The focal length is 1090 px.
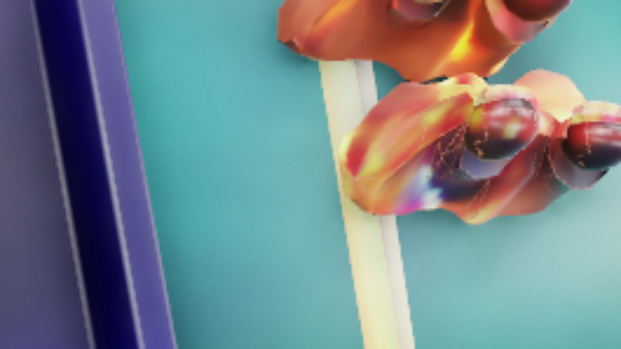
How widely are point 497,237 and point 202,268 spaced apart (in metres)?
0.092

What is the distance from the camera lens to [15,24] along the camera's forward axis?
9.68 inches

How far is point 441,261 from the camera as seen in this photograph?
0.968 feet

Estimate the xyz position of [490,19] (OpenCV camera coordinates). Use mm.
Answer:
(47, -40, 287)

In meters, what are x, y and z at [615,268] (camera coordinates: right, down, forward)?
(0.093, 0.028, 0.328)

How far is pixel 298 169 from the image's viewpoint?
0.278 m

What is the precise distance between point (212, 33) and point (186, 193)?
0.041 meters

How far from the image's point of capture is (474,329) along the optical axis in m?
0.296

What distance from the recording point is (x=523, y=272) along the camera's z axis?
30.9cm

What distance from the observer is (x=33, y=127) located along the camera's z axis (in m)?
0.243

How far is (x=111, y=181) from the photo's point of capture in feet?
0.766

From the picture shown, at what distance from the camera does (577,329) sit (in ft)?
1.033

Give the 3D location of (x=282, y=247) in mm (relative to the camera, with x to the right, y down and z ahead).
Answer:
(-7, 18, 271)

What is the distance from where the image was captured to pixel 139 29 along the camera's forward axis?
0.867 feet
